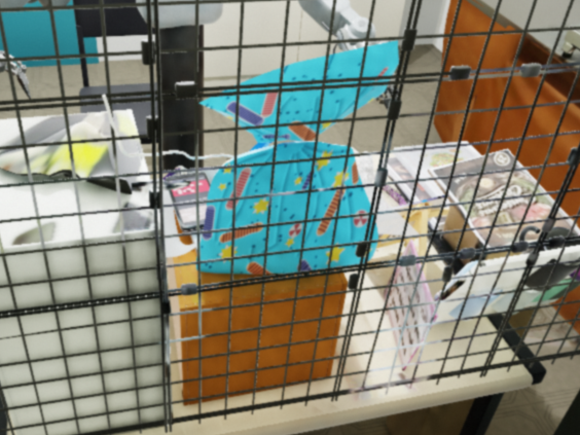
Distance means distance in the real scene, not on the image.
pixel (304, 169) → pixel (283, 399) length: 16.7 inches.
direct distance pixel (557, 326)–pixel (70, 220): 79.6 inches.
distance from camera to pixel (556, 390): 83.1 inches.
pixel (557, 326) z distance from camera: 92.5 inches.
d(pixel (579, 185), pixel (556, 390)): 27.9 inches.
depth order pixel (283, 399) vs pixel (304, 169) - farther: Pixel (283, 399).
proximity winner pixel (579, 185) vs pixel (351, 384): Pixel (351, 384).
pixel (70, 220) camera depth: 31.2 inches.
